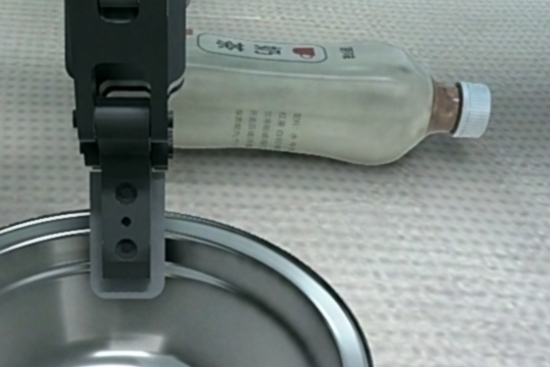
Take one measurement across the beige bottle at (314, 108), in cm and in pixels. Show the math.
Actual span ≈ 6.3 cm
Endpoints: (310, 154), (321, 42)
Span in the image = √((321 − 310)² + (154 − 42)²) = 113 px
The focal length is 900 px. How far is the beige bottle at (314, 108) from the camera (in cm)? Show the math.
Distance = focal length × actual span / span in the image = 900 × 6.3 / 113 = 50.2 cm
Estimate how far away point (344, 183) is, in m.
0.499
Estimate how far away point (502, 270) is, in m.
0.442
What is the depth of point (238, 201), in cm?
47.5
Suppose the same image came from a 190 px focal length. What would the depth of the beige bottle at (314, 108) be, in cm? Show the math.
Distance = focal length × actual span / span in the image = 190 × 6.3 / 113 = 10.6 cm
